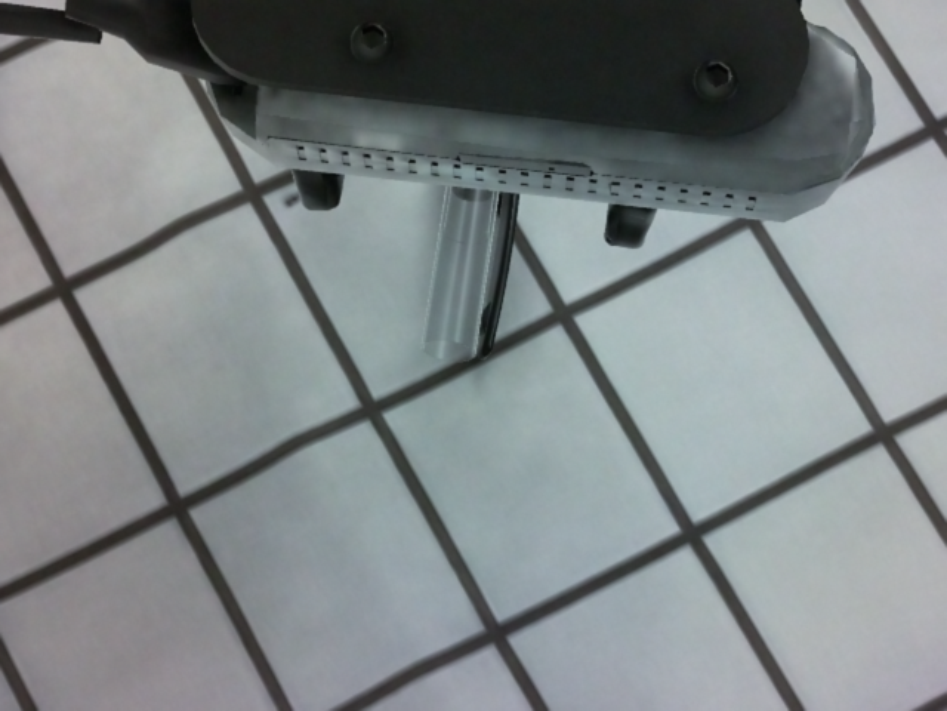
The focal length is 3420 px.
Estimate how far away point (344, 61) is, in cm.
44.6
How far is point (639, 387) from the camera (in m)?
0.610
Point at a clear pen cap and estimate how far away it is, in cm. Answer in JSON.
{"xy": [456, 307], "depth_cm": 60.4}
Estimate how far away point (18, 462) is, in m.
0.604
